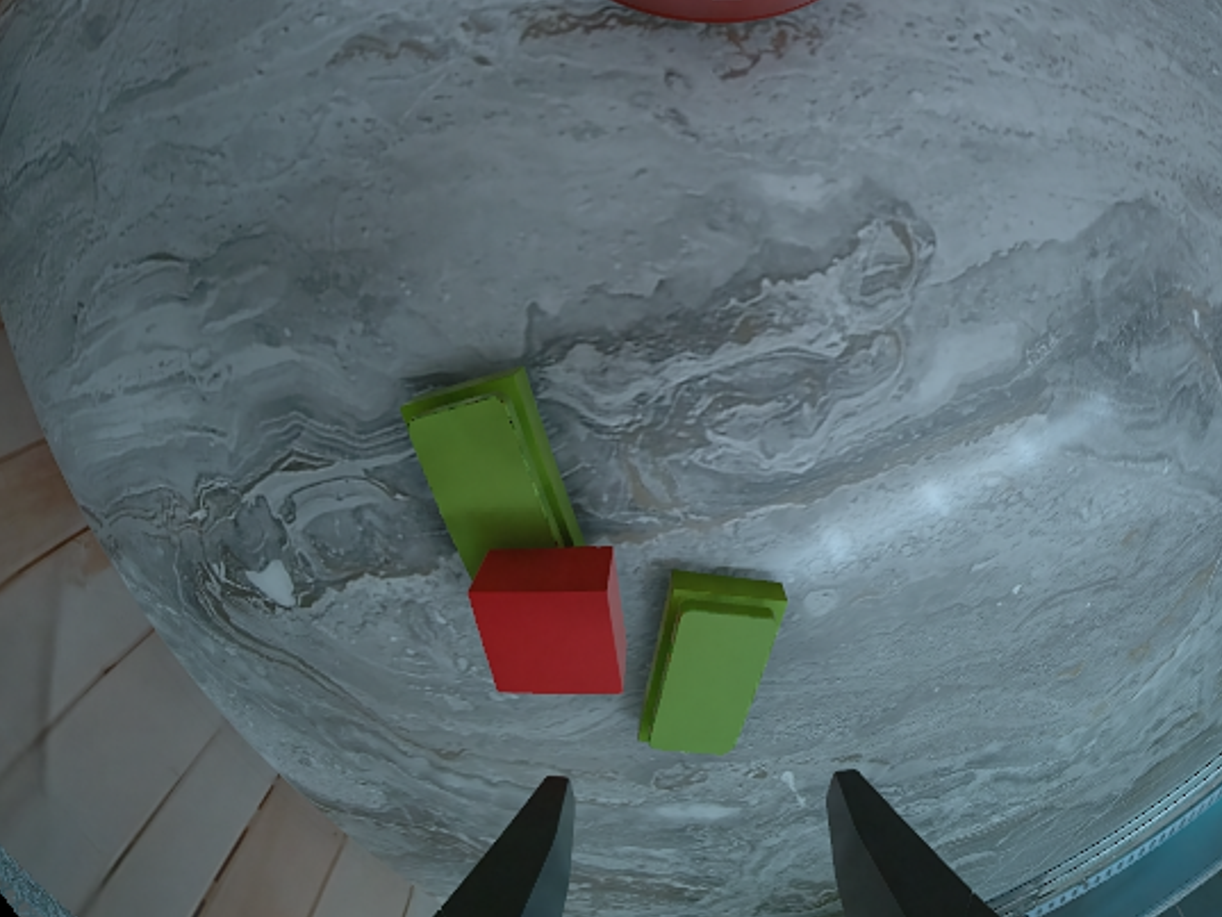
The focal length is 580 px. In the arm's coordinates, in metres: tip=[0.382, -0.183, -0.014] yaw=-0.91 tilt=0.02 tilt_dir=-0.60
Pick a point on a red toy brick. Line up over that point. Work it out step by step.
Red toy brick: at (560, 617)
Where the gripper would land: (688, 597)
Offset right in the image ≈ -0.029 m
Offset up in the image ≈ 0.011 m (measured parallel to the ground, though from here the point appears below the landing spot)
Image right, in the arm's axes = (cos(yaw), sin(yaw)) = (cos(-0.91), sin(-0.91)) = (0.614, -0.790)
Image up, in the arm's axes = (-sin(yaw), cos(yaw)) = (0.790, 0.614)
Move = offset right × image right + offset up × image up = -0.029 × (0.614, -0.790) + 0.011 × (0.790, 0.614) = (-0.009, 0.030) m
Goal = tip + move = (0.382, -0.183) + (-0.009, 0.030) = (0.373, -0.153) m
Length of the move = √((-0.009)² + 0.030²) = 0.031 m
Lined up already (within 0.02 m)? 0.031 ≥ 0.02, so no
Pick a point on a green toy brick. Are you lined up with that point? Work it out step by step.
Green toy brick: at (481, 433)
Where the gripper would land: (688, 597)
Offset right in the image ≈ -0.048 m
Offset up in the image ≈ 0.049 m
Image right, in the arm's axes = (cos(yaw), sin(yaw)) = (cos(-0.91), sin(-0.91)) = (0.614, -0.790)
Image up, in the arm's axes = (-sin(yaw), cos(yaw)) = (0.790, 0.614)
Move = offset right × image right + offset up × image up = -0.048 × (0.614, -0.790) + 0.049 × (0.790, 0.614) = (0.009, 0.068) m
Goal = tip + move = (0.382, -0.183) + (0.009, 0.068) = (0.391, -0.115) m
Length of the move = √(0.009² + 0.068²) = 0.069 m
Lined up (within 0.02 m)? 0.069 ≥ 0.02, so no
